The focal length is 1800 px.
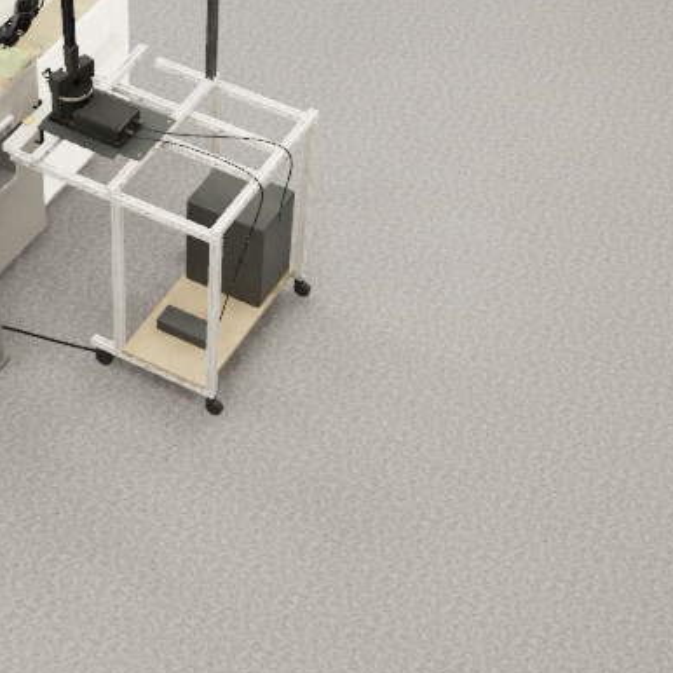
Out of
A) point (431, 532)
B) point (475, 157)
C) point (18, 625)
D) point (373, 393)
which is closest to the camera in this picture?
point (18, 625)

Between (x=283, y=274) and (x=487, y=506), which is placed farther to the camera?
(x=283, y=274)

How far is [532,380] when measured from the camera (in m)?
4.327

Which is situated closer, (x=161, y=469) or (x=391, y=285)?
(x=161, y=469)

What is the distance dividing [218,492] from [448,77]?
160.8 cm

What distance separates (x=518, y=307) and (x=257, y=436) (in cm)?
77.7

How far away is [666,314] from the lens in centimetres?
450.7

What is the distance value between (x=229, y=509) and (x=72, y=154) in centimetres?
113.4

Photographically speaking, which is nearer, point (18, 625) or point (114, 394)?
point (18, 625)

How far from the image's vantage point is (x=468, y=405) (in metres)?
4.261

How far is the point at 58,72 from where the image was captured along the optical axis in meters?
3.840

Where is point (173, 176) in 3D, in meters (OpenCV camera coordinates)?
(-0.430, -0.421, 4.718)

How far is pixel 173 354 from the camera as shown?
13.719 ft

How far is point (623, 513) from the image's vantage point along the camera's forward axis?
4.083 m

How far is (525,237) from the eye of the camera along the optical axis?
4.656m

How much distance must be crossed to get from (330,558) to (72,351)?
2.736ft

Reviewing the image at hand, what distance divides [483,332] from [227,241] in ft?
2.262

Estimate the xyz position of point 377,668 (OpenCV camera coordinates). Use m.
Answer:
(0.082, 0.681, 3.765)

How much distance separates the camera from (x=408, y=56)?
5126mm

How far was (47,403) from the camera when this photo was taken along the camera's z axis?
416.9cm

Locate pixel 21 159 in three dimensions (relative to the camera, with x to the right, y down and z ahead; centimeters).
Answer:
(-68.9, -38.6, 389.0)

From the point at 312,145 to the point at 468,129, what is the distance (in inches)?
37.08

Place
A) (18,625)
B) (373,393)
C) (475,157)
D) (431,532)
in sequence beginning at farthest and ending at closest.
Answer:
1. (475,157)
2. (373,393)
3. (431,532)
4. (18,625)
